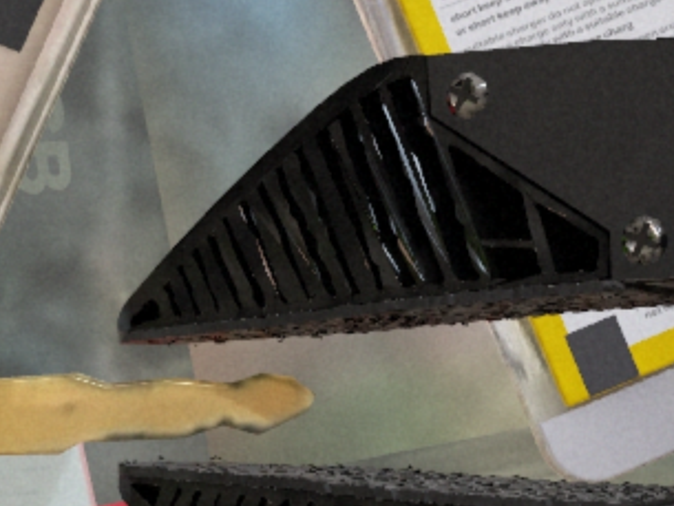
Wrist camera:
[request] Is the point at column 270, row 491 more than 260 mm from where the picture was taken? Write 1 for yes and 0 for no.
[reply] 0
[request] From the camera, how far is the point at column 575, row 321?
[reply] 310 mm
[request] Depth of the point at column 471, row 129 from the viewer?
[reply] 168 mm
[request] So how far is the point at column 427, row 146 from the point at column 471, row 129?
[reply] 9 mm
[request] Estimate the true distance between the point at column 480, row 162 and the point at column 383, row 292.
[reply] 17 mm
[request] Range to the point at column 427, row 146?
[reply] 175 mm
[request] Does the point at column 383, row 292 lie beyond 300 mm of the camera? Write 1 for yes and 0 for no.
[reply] 0
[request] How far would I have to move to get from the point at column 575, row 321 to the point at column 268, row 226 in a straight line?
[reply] 139 mm
